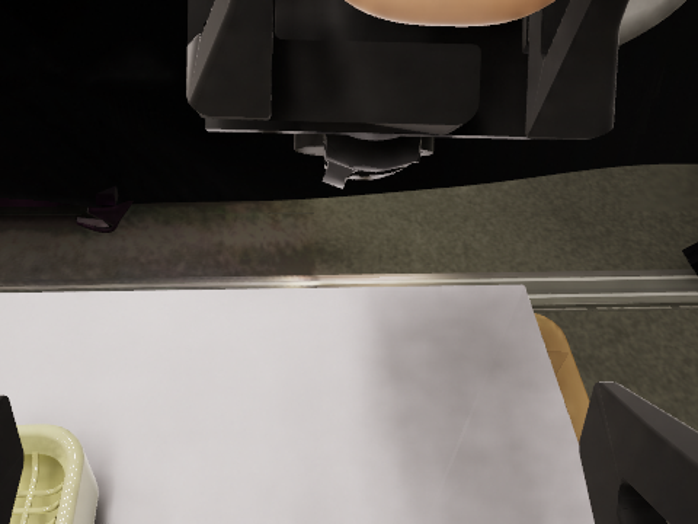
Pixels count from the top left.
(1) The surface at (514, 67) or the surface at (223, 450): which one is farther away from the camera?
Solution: The surface at (223, 450) is more distant.
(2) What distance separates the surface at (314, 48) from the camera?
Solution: I'd estimate 18.7 cm.
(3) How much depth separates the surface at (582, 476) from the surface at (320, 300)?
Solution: About 7.8 cm further away.
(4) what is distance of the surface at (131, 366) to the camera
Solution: About 40.7 cm.
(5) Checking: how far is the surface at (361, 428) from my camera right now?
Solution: I'd say 38.5 cm.
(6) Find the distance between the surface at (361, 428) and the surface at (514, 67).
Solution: I'd say 22.7 cm.
